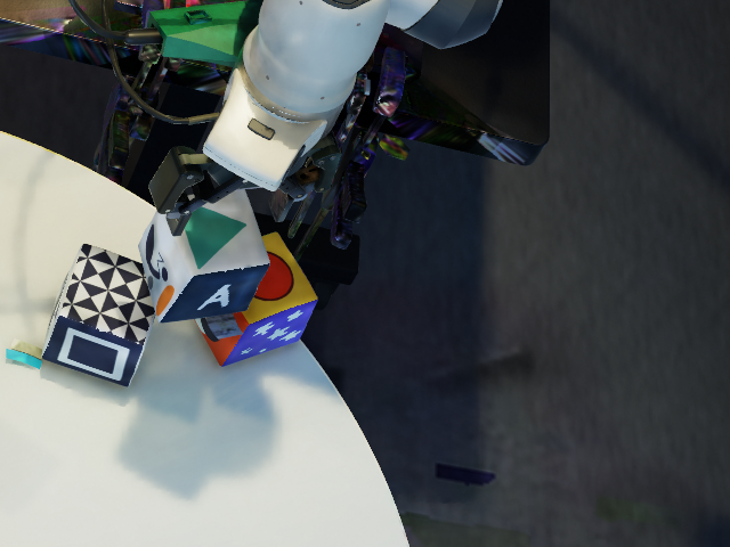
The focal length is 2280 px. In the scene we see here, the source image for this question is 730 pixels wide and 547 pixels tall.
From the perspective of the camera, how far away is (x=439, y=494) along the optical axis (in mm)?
2902

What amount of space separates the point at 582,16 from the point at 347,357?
0.758 m

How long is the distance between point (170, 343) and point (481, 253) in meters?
1.165

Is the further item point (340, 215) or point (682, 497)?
point (682, 497)

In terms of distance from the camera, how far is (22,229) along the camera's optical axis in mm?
2027

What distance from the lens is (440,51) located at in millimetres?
2259

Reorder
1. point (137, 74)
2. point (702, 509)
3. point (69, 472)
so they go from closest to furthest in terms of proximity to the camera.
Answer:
point (69, 472), point (137, 74), point (702, 509)

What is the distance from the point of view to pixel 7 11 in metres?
2.116

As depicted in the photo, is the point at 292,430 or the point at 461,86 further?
the point at 461,86

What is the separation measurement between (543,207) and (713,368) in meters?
0.325

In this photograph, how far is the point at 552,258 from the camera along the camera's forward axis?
10.373ft

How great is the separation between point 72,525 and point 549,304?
133.2cm

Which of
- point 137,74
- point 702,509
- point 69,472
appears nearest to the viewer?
point 69,472

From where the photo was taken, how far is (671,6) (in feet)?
11.467

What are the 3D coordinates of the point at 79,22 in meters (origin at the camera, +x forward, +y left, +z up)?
(2.137, 0.267, 0.235)

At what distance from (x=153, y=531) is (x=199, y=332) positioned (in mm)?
204

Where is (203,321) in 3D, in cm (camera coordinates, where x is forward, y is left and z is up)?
(201.3, 14.2, -4.3)

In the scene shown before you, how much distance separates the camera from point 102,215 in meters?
2.062

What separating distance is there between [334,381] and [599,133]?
62.9cm

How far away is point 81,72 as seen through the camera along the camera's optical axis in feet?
10.081

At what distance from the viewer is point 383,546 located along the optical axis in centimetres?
197.5

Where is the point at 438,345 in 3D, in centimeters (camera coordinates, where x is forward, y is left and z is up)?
(302.2, -9.7, -9.6)

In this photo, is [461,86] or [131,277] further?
[461,86]
